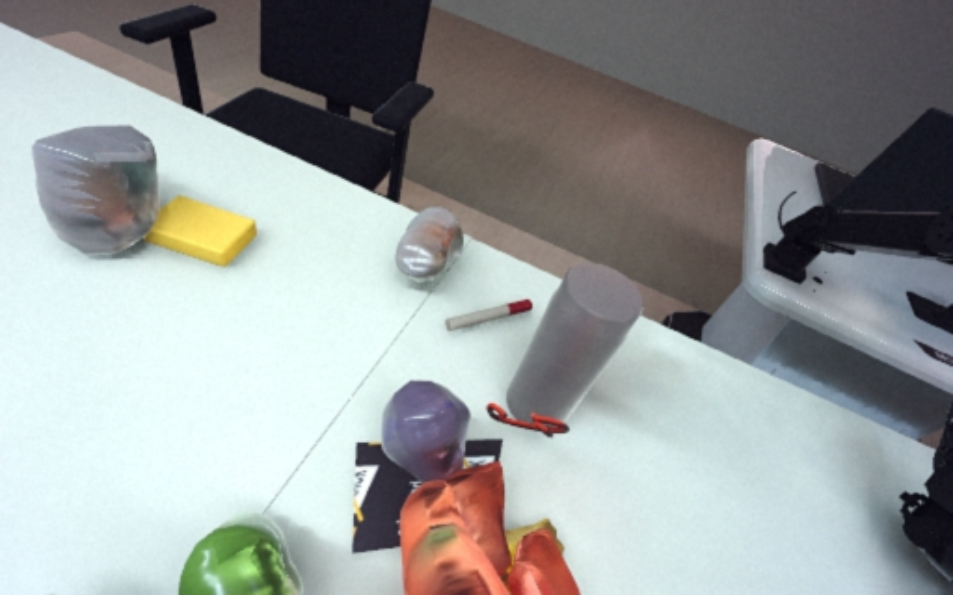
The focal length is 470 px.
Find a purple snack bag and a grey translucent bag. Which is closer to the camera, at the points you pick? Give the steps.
Purple snack bag: at (417, 445), depth ≈ 35.4 cm
Grey translucent bag: at (116, 205), depth ≈ 48.2 cm
Comparison: 35.4 < 48.2
Answer: purple snack bag
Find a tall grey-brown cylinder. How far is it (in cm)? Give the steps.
Location: (574, 318)
Edges: (536, 327), (604, 367)
Size in pixels = sqrt((604 - 536)^2 + (367 - 327)^2) = 79 px
True size ≈ 6.9 cm
Distance = focal length * true size / size in pixels = 470 * 6.9 / 79 = 41.1 cm
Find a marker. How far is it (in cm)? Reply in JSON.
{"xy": [477, 318], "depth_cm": 56.6}
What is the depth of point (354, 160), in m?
1.22
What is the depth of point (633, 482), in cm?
47.8
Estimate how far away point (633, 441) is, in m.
0.51
